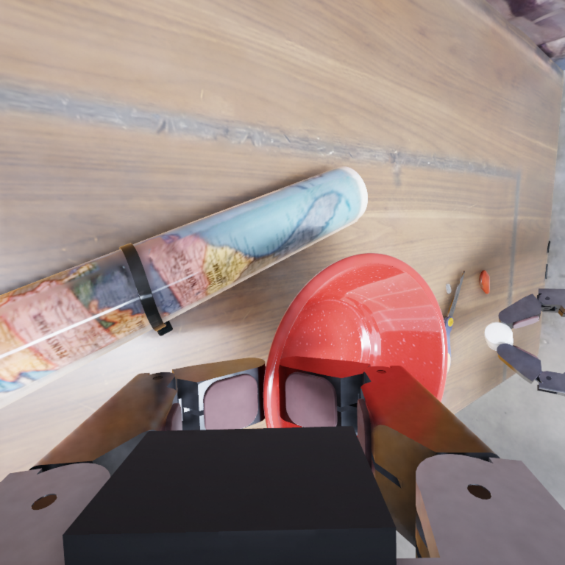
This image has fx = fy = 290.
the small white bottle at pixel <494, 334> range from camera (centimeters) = 41.4
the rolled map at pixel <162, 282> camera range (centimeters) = 20.1
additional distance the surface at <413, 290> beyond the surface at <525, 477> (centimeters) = 14.6
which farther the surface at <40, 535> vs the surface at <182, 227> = surface at <182, 227>
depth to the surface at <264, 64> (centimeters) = 29.0
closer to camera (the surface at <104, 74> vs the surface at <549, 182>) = surface at <104, 74>
